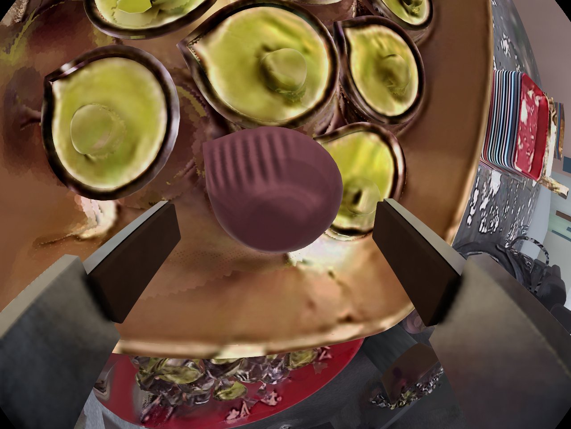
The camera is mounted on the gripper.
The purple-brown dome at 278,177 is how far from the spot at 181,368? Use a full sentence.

From the spot at 181,368 to the purple-brown dome at 278,177 it is 0.313 m.

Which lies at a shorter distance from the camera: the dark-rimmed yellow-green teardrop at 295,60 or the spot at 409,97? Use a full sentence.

Measured from the camera, the closer of the dark-rimmed yellow-green teardrop at 295,60 and the spot at 409,97 is the dark-rimmed yellow-green teardrop at 295,60.

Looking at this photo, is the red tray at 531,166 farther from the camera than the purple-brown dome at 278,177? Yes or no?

yes

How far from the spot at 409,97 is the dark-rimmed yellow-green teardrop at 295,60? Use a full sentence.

The real-world distance between the dark-rimmed yellow-green teardrop at 295,60 and the spot at 409,97 is approximately 0.086 m.

